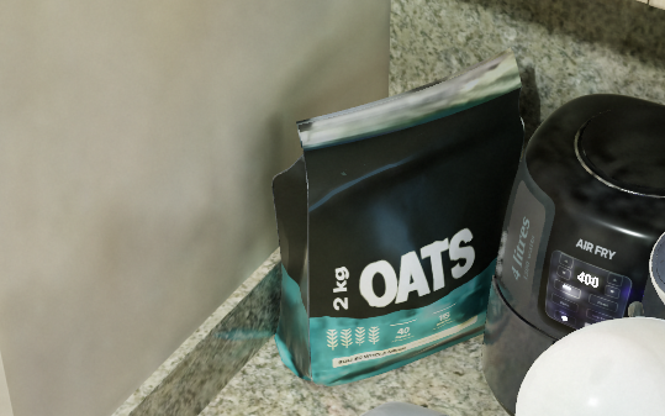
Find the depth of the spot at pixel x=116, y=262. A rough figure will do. Around 1.4m.
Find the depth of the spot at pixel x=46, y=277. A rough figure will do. Around 1.3m.
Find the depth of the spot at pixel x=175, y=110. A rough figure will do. Around 1.4m.
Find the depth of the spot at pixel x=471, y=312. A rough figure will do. Around 1.7m.
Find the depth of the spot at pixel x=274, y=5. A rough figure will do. Around 1.5m.
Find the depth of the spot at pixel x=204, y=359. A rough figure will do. Around 1.6m.
